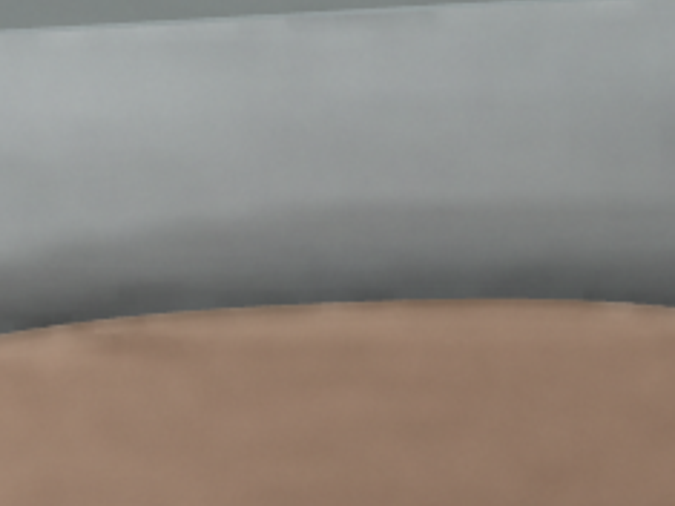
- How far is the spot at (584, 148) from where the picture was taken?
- Approximately 10.9 centimetres
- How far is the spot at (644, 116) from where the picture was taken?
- Approximately 10.8 centimetres
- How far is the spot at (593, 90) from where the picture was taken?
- Approximately 10.7 centimetres
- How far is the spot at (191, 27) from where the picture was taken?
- Approximately 10.4 centimetres
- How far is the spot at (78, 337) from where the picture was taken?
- Approximately 9.2 centimetres
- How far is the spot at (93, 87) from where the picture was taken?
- Approximately 10.5 centimetres
